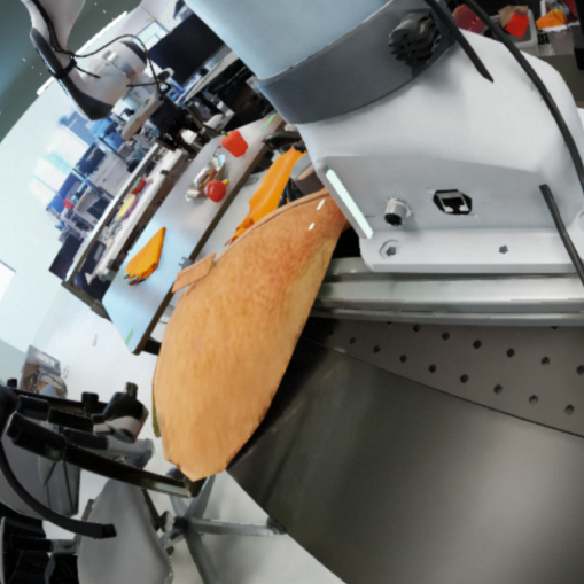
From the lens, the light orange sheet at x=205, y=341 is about 30 cm away.
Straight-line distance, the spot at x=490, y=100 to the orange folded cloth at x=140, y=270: 76 cm.
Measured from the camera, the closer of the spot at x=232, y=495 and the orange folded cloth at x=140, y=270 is the orange folded cloth at x=140, y=270.
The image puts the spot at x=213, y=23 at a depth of 14 cm.
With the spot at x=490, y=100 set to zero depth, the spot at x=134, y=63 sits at 38 cm.
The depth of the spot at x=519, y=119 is 12 cm.
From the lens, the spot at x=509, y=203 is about 15 cm away.
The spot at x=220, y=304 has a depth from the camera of 30 cm.
